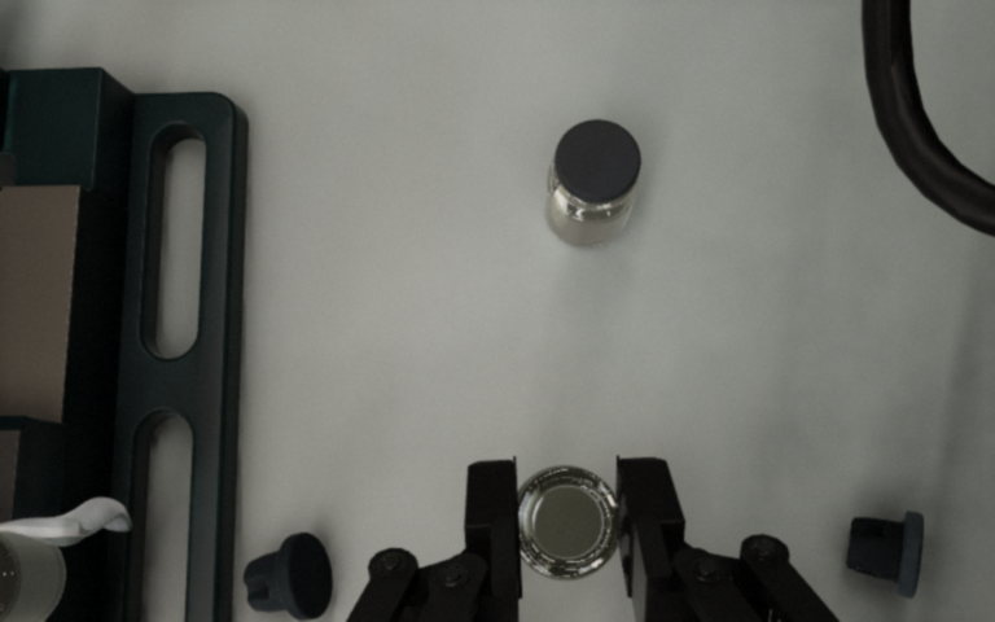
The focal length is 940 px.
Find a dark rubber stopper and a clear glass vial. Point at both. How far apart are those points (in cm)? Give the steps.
Dark rubber stopper: pixel (292, 586), depth ≈ 20.1 cm
Clear glass vial: pixel (553, 516), depth ≈ 19.6 cm
Offset in the image plane ≈ 5.8 cm
Depth offset = 20.1 - 19.6 = 0.5 cm
Total distance = sqrt(offset in the image plane^2 + depth offset^2) = sqrt(5.8^2 + 0.5^2) = 5.8 cm
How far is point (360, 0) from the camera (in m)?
0.254
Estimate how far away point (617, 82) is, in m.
0.247
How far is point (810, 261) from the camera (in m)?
0.235
